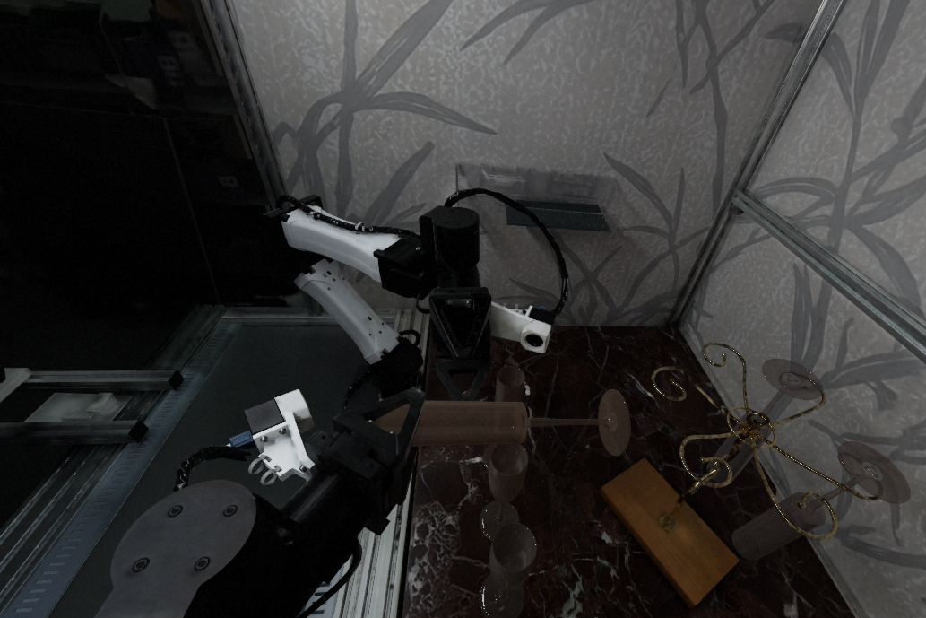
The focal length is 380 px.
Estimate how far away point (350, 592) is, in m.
0.572
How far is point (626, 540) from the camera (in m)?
0.655
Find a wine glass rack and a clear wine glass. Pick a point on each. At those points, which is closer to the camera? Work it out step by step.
Wine glass rack: pixel (645, 492), depth ~ 70.0 cm
Clear wine glass: pixel (788, 380), depth ~ 49.6 cm
Comparison: 49.6 < 70.0
Closer: clear wine glass
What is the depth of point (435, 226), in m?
0.453
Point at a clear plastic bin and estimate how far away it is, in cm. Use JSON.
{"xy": [552, 190], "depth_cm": 86.0}
